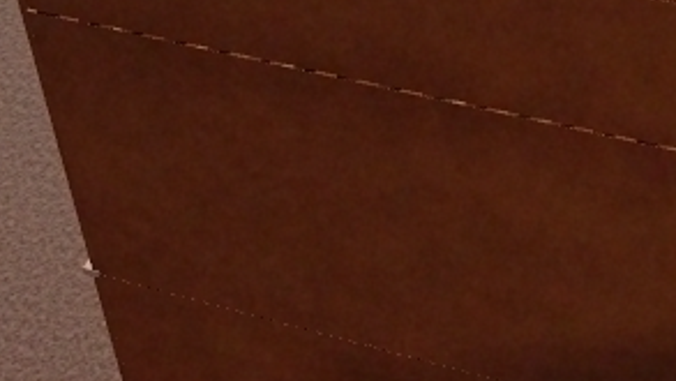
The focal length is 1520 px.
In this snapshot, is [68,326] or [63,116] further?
[68,326]

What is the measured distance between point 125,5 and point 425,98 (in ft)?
0.827

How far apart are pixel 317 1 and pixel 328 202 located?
19.9cm

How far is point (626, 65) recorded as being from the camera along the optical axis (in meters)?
1.030

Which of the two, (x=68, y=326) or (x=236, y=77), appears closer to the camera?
(x=236, y=77)

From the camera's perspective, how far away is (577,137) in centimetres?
108.7

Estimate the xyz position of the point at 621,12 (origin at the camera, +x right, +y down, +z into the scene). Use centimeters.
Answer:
(18.9, -11.9, 100.3)

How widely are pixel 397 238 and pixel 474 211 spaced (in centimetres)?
8.5

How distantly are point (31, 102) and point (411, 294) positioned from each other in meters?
1.565

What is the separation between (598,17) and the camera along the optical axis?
3.327 feet

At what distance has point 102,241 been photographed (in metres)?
1.412

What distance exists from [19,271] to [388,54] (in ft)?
4.586

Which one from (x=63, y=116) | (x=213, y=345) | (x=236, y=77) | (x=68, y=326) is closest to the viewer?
(x=236, y=77)

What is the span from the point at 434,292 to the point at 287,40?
0.257m

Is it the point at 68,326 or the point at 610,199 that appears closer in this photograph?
the point at 610,199

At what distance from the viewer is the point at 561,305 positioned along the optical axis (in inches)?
47.66

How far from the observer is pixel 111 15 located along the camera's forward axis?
3.985ft

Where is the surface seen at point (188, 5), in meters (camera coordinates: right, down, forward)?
(-0.113, -0.140, 1.172)

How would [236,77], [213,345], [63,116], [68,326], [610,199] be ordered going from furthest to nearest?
[68,326], [213,345], [63,116], [236,77], [610,199]

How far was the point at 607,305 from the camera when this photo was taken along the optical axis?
3.898 feet

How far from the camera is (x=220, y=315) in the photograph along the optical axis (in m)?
1.411

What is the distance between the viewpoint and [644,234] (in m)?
1.121

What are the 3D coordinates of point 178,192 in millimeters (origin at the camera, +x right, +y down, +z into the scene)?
(-135, 2, 1320)
